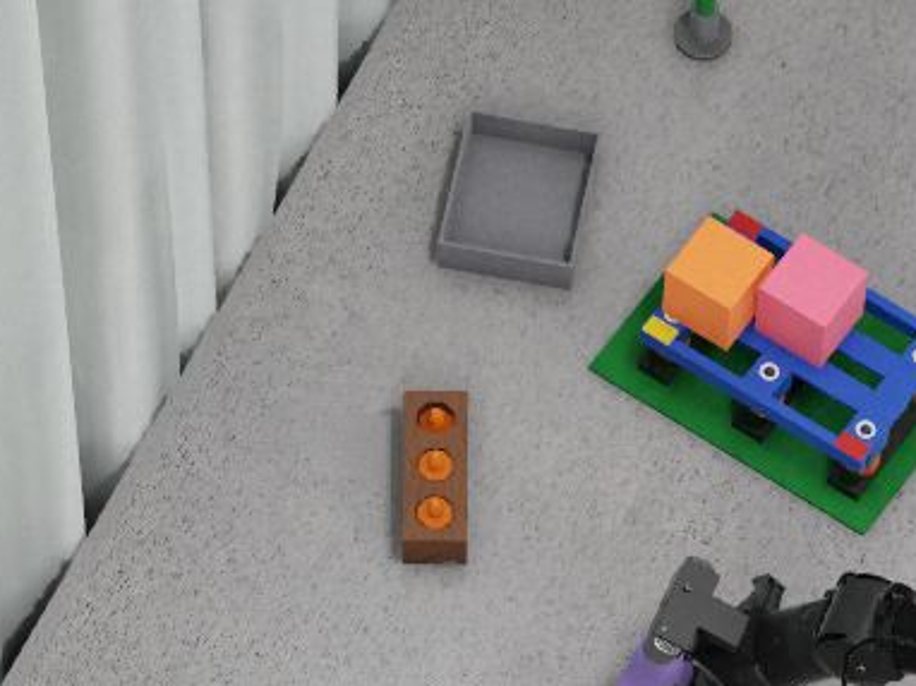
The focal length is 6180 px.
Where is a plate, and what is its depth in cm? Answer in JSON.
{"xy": [696, 406], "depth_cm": 465.5}
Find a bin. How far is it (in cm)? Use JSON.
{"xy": [521, 169], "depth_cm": 474.2}
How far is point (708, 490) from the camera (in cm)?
462.7
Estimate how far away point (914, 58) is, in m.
4.812
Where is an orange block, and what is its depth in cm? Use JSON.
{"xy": [727, 265], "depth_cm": 457.4}
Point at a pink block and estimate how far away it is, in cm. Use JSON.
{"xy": [797, 296], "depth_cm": 456.5}
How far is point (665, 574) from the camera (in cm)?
459.3
